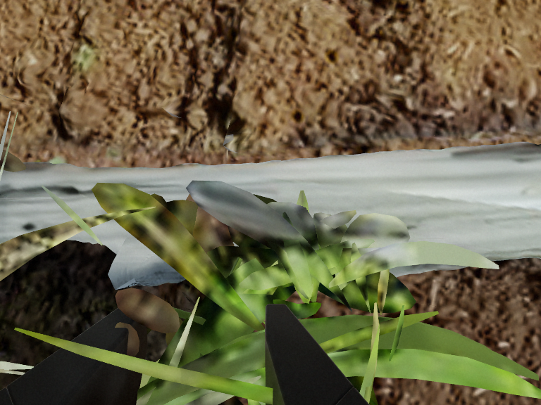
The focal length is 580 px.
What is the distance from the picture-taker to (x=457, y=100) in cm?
21.8

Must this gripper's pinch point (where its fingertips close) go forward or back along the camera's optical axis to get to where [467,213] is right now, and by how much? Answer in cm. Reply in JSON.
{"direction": "forward", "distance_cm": 7.1}

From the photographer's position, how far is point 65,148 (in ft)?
0.800

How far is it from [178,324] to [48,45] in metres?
0.199

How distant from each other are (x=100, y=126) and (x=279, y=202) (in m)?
0.145

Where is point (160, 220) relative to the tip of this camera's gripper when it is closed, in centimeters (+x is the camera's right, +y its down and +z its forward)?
(-0.9, -2.2, 0.6)

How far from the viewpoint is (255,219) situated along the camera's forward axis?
117 millimetres

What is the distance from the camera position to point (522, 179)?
0.195 metres

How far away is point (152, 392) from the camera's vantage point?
110 millimetres

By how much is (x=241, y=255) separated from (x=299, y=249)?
20mm

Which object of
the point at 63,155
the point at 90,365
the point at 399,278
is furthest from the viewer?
the point at 63,155

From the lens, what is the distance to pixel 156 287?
0.208 m

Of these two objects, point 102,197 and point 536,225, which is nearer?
point 102,197

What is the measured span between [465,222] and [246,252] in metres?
0.089

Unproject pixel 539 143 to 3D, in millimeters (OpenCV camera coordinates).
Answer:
(103, -23, 222)

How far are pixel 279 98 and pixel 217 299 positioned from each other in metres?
0.120

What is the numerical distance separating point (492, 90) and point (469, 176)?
0.178ft

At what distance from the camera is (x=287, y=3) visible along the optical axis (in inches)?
9.04

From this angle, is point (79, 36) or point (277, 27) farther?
point (79, 36)

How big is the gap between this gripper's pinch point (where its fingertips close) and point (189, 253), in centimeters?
1.6

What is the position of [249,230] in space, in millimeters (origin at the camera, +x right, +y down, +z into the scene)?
(-4, 6, 118)

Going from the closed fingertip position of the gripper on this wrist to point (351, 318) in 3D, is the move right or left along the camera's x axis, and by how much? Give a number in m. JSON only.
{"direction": "right", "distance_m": 0.032}

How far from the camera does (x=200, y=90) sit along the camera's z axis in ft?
0.791

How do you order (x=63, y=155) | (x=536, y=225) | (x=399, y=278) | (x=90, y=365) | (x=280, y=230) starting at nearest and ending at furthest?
(x=90, y=365)
(x=280, y=230)
(x=536, y=225)
(x=399, y=278)
(x=63, y=155)

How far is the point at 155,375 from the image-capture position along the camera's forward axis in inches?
2.87

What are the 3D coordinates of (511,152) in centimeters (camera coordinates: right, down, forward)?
(8.2, -1.7, 19.6)

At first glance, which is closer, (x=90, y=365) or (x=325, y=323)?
(x=90, y=365)
